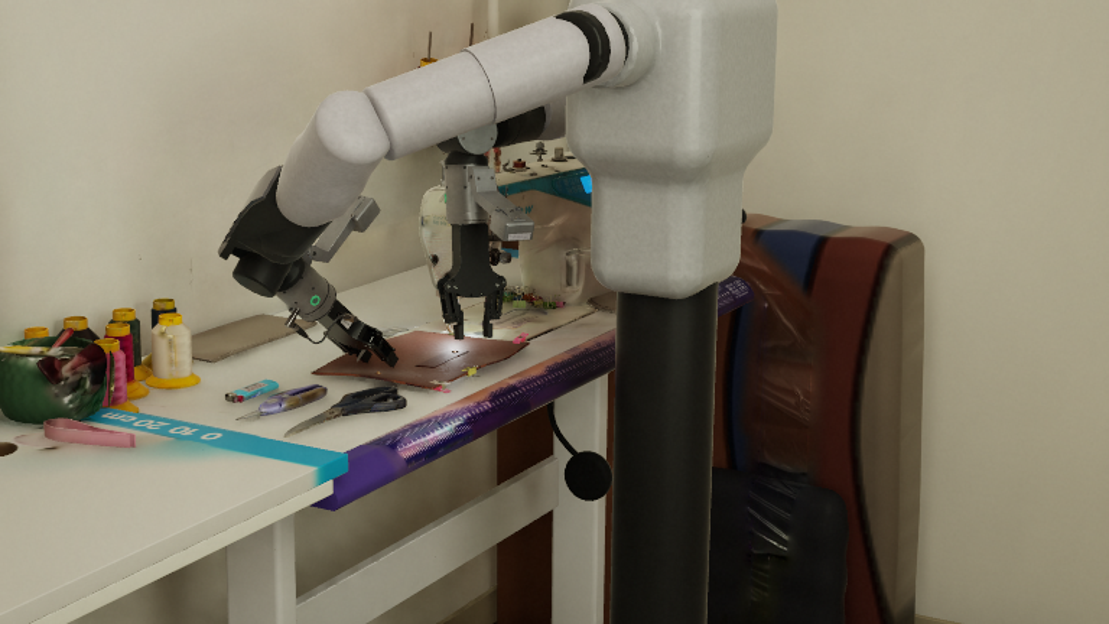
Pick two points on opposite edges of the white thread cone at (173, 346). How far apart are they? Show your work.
Actual span: about 10.0 cm
Edges: (173, 313), (173, 388)
Apparent span = 388 - 313 = 75 px
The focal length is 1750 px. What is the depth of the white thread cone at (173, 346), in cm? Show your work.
Distance = focal length * actual span / apparent span = 1750 * 10.0 / 75 = 233.3 cm
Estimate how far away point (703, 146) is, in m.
2.061
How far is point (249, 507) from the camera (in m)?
1.787
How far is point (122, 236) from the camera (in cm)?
235.6
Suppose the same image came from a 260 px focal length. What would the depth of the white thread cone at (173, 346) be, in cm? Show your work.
Distance = focal length * actual span / apparent span = 260 * 10.0 / 75 = 34.7 cm
